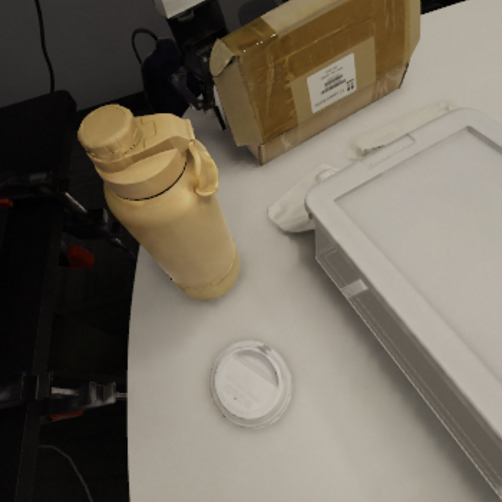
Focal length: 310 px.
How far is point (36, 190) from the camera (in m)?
0.324
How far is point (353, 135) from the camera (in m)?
0.484
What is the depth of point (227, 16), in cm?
145.9
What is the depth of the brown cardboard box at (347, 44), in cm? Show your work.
Physical size ≈ 30.9 cm
Opposite edges: (223, 111), (420, 5)
Apparent size = √((420 − 223)² + (111 − 5)²) = 224 px
Depth = focal length × physical size / apparent size = 310 × 30.9 / 224 = 42.8 cm
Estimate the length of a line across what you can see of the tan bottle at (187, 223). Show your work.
Physical size ≈ 8.0 cm
Opposite edges: (146, 250), (219, 204)
Apparent size = √((219 − 146)² + (250 − 204)²) = 86 px
